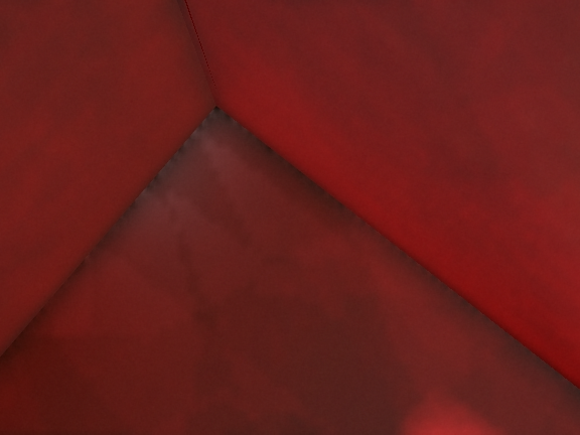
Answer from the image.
Tell me the distance between the camera and pixel (79, 351). Use cm. Reply in plain English. -> The camera sees pixel (79, 351) at a depth of 13.5 cm.
How far from the camera would you say pixel (535, 368) is? Use cm. Reply in plain English. -> From the viewpoint of this photo, pixel (535, 368) is 13.2 cm away.
What distance is pixel (345, 107) from the camera at? Use cm. Reply in plain English. -> Seen from the camera, pixel (345, 107) lies at a depth of 9.5 cm.
What's the depth of pixel (221, 393) in this frame? Use cm. Reply in plain English. -> From where the picture was taken, pixel (221, 393) is about 13.3 cm away.
What's the depth to pixel (255, 101)? Use cm. Reply in plain English. -> The depth at pixel (255, 101) is 12.1 cm.
Give the depth of pixel (87, 214) relative to the camera. Use cm. Reply in plain English. -> In this image, the depth of pixel (87, 214) is roughly 12.6 cm.
What is the distance between the camera and pixel (261, 80)? Use cm. Reply in plain English. -> The z-distance from the camera to pixel (261, 80) is 10.9 cm.
how far is it pixel (255, 101) to pixel (87, 214)
Use cm. Reply in plain English. -> Going straight from pixel (255, 101) to pixel (87, 214) covers 3.1 cm.
